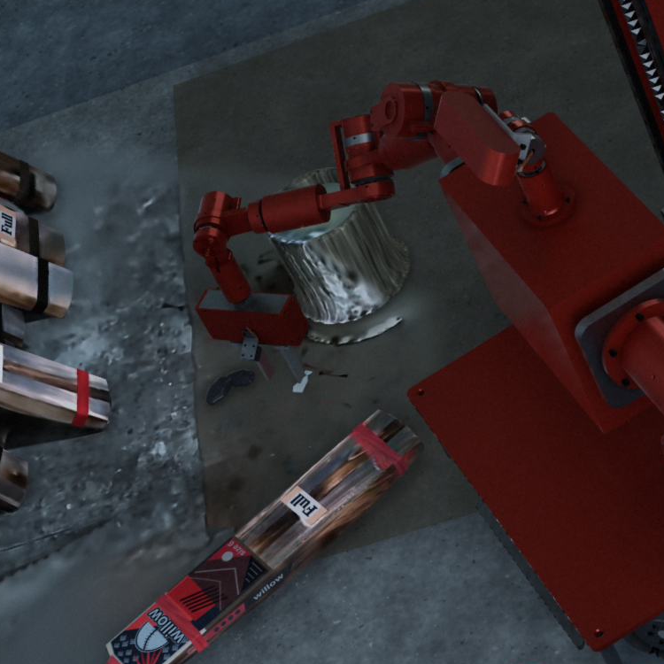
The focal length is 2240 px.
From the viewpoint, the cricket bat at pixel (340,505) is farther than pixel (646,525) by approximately 0.52 metres.
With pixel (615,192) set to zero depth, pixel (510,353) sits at 0.46 metres.
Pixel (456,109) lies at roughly 2.57 metres from the camera.
